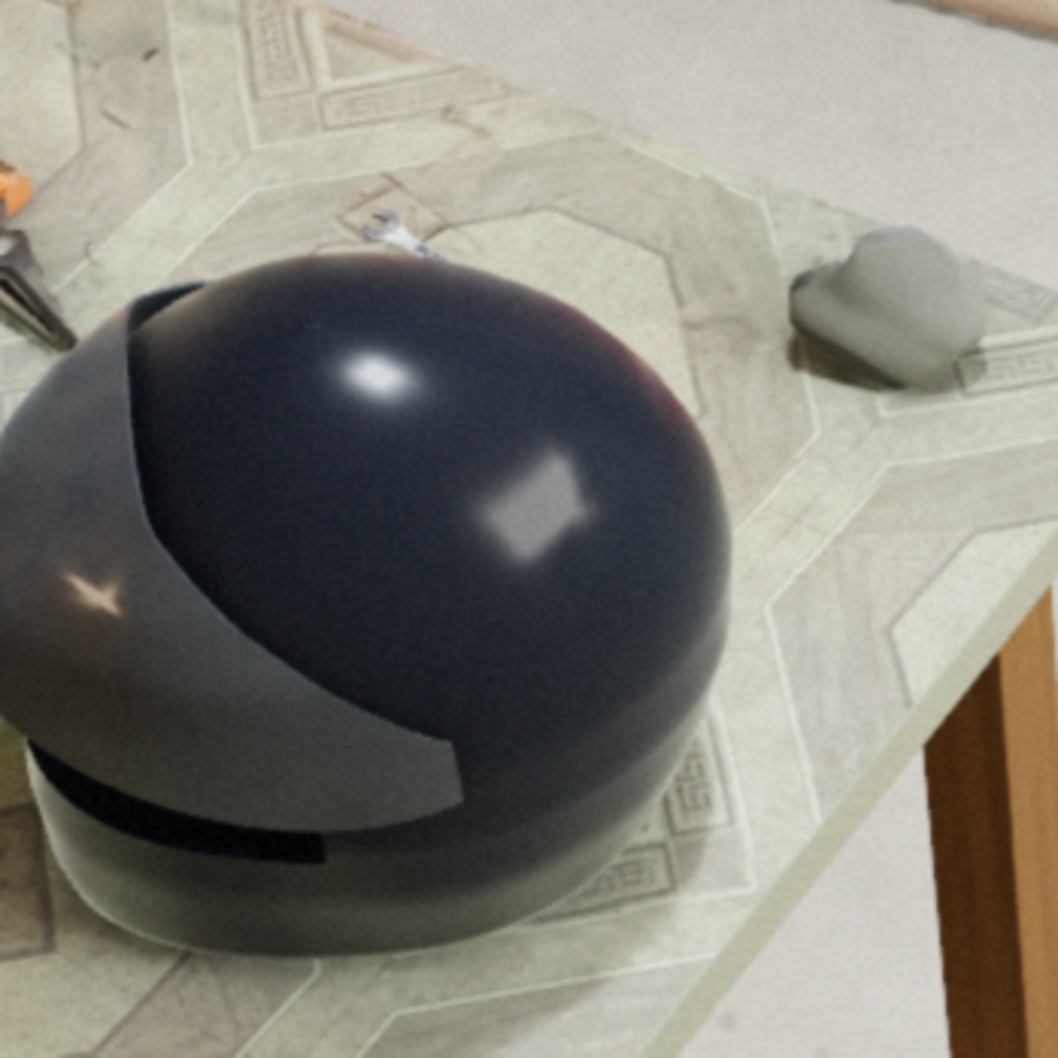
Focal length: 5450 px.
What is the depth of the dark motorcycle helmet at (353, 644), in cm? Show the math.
Physical span ≈ 28.7 cm
Endpoints: (261, 263), (427, 949)
Apparent span = √((427 - 261)² + (949 - 263)²) = 706 px
Distance from the camera = focal length × physical span / apparent span = 5450 × 28.7 / 706 = 221.6 cm
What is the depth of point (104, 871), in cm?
216.5
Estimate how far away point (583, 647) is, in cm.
206.0
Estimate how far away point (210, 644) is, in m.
2.032
